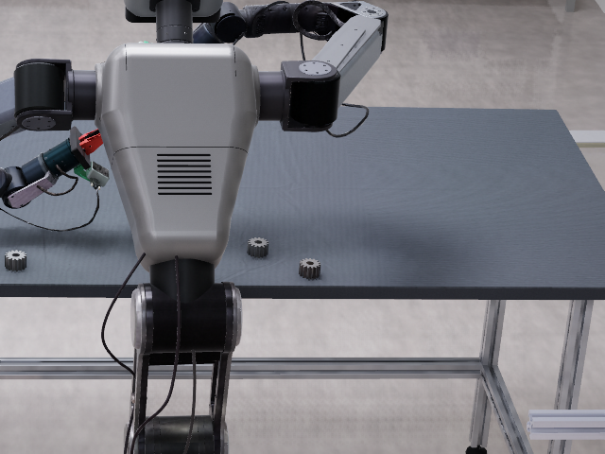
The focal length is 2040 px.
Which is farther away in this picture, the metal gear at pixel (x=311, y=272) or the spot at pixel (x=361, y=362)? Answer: The spot at pixel (x=361, y=362).
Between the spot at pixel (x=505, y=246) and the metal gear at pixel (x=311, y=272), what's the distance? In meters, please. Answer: Approximately 0.45 m.
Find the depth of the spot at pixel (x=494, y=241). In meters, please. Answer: Approximately 4.23 m.
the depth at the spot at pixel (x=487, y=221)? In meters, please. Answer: Approximately 4.31 m.
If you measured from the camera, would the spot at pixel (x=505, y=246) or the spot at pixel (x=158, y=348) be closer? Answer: The spot at pixel (x=158, y=348).
